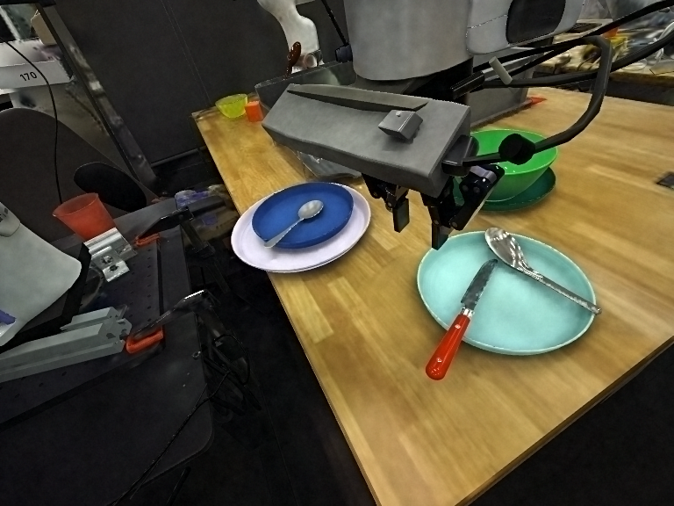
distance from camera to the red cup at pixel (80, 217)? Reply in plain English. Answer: Its depth is about 55.2 cm.
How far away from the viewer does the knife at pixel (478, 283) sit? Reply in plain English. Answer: About 36.5 cm.
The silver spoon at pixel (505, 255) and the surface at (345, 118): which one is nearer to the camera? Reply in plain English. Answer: The nearer one is the surface at (345, 118).
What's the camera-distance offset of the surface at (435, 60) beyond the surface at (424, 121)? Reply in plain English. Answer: Close to 2.6 cm.
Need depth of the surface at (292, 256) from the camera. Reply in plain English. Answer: 47.7 cm.
